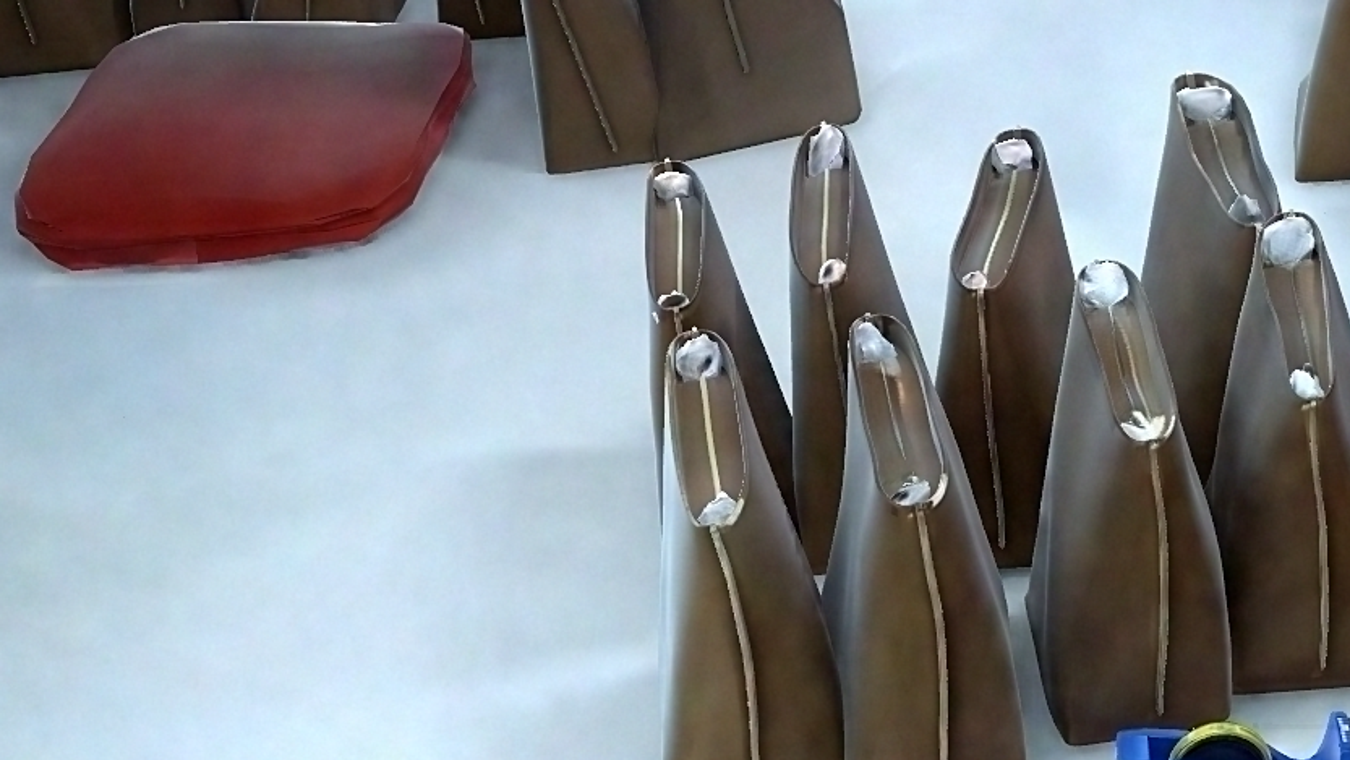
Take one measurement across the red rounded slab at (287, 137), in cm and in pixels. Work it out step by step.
Physical size ≈ 47.2 cm
Edges: (34, 152), (450, 128)
Size in the image = √((450 - 34)² + (152 - 128)²) = 417 px
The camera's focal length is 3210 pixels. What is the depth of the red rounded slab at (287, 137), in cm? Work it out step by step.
Depth = focal length · physical size / size in the image = 3210 · 47.2 / 417 = 363.3 cm
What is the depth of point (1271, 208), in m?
2.82
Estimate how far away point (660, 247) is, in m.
2.87
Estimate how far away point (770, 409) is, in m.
2.89
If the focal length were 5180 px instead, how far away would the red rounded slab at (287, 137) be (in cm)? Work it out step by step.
Depth = focal length · physical size / size in the image = 5180 · 47.2 / 417 = 586.3 cm
